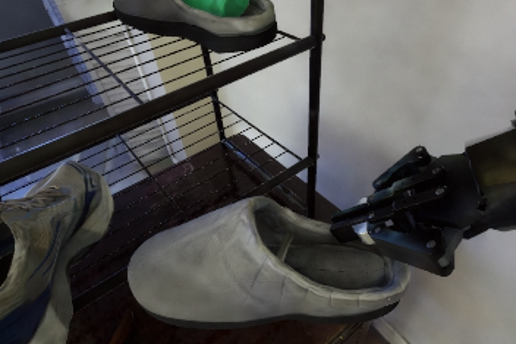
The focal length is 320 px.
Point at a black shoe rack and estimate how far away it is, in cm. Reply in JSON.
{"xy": [94, 133], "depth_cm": 25.8}
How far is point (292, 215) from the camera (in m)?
0.312
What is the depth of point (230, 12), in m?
0.335
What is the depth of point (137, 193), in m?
0.662
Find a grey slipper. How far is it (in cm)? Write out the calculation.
Location: (207, 287)
Edge pixels: (265, 197), (270, 321)
Span in the image = √((270 - 265)² + (321 - 197)²) = 124 px
True span ≈ 10.8 cm
Distance = focal length · true span / span in the image = 320 · 10.8 / 124 = 27.9 cm
